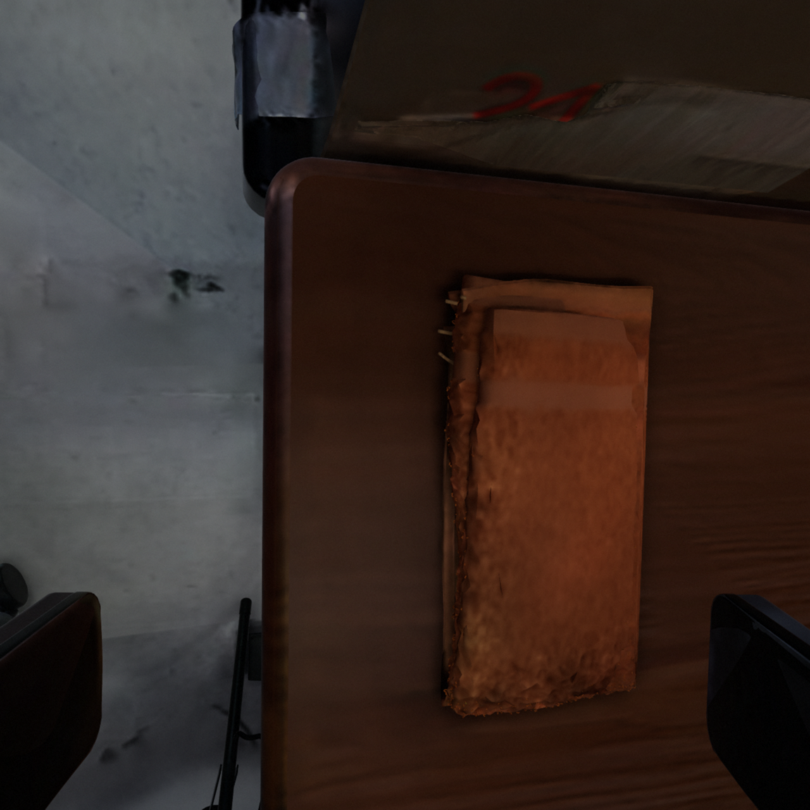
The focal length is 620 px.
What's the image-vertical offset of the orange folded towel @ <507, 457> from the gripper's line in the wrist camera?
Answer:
6 millimeters up.
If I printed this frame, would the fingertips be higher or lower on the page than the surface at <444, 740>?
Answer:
Higher.
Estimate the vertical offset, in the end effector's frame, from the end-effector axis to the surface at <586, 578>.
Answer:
43 millimeters down.
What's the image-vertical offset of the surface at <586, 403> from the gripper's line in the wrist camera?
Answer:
25 millimeters up.
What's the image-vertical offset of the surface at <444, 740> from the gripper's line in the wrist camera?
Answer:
109 millimeters down.
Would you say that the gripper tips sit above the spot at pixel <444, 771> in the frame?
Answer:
Yes.
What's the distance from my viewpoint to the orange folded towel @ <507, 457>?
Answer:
227 millimeters.
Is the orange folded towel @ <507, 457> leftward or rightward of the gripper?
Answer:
Right.
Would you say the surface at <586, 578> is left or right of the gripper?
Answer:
Right.
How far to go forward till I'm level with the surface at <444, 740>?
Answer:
137 millimeters.
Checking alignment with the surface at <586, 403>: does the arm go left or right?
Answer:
Right.
